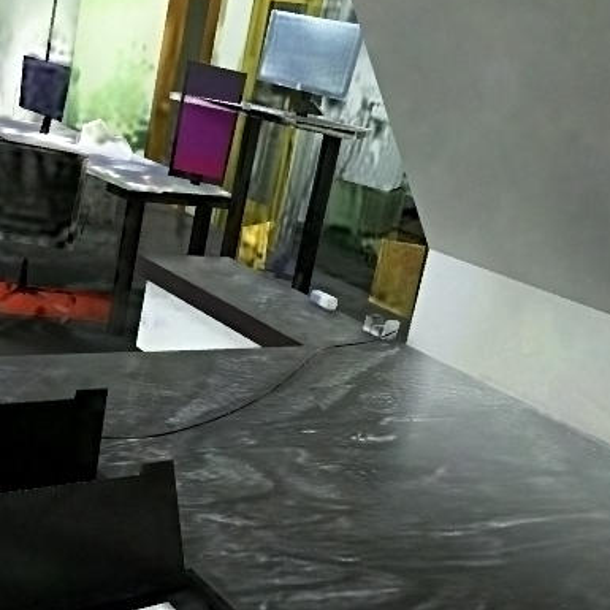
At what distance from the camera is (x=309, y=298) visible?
166.8 centimetres

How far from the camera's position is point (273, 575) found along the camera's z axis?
0.715m

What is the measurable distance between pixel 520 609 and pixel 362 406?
43.7cm

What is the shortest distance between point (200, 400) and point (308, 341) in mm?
364

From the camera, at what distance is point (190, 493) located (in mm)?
822

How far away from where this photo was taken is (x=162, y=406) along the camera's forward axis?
3.315 ft

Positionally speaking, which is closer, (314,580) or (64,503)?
(64,503)

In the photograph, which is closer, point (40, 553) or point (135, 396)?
point (40, 553)

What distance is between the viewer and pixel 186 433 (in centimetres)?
95.2

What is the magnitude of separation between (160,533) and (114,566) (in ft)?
0.148

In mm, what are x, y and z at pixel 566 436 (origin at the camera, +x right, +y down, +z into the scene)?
(352, 178, 1208)

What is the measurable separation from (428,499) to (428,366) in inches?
19.34

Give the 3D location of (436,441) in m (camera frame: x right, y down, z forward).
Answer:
(0.160, 0.166, 1.088)

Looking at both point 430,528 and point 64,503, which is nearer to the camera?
point 64,503

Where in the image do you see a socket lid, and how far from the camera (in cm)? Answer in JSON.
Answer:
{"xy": [18, 536], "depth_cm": 61.5}

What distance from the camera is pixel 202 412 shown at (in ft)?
3.337

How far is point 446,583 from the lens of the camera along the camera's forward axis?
0.761 metres

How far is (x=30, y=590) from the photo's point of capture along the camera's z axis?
61.3 centimetres
